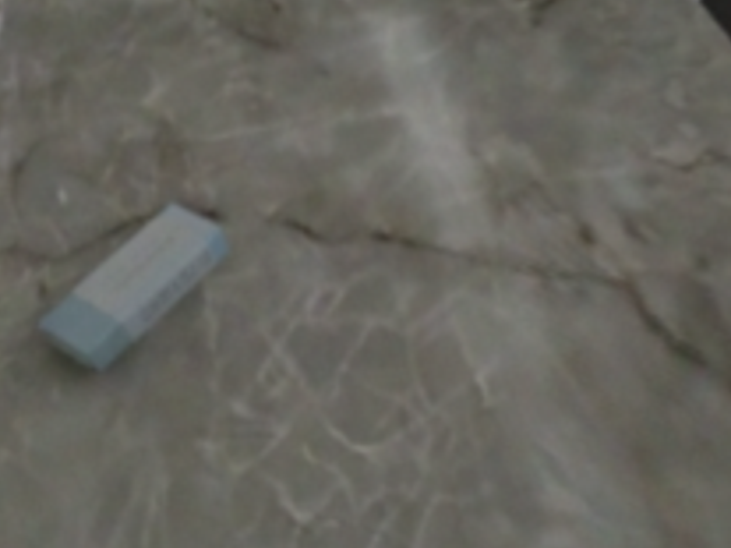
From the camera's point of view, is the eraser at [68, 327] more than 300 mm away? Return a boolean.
False
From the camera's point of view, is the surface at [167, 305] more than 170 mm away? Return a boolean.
True
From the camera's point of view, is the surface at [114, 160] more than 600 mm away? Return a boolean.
False
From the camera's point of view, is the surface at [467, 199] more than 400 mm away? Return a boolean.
False
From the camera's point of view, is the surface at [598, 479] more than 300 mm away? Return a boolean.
False
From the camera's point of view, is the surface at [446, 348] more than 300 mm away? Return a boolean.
False
